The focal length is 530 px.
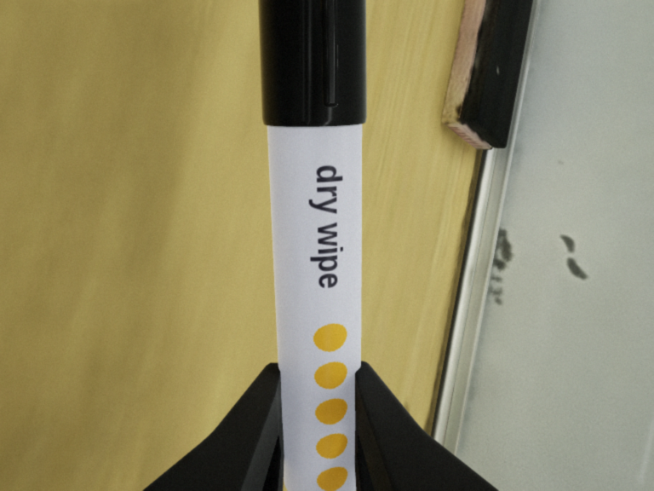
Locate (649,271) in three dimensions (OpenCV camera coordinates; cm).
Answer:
(17.1, 1.4, 28.1)

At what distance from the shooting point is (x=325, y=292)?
9.4 centimetres

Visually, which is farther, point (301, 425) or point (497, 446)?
point (497, 446)

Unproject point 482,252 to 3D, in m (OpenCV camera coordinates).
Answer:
(0.093, 0.004, 0.317)

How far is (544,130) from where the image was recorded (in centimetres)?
31.2

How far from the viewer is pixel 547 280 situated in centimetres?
30.3

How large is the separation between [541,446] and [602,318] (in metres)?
0.079

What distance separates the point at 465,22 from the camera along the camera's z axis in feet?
0.908

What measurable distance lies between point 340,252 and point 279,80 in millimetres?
30

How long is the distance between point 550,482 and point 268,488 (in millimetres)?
253

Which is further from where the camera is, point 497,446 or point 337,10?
point 497,446

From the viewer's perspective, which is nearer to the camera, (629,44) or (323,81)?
(323,81)

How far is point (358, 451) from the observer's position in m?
0.101

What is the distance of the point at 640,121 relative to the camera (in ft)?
0.948

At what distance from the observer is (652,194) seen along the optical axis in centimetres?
28.3

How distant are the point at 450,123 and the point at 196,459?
0.239 metres

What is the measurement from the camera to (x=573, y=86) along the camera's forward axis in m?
0.306
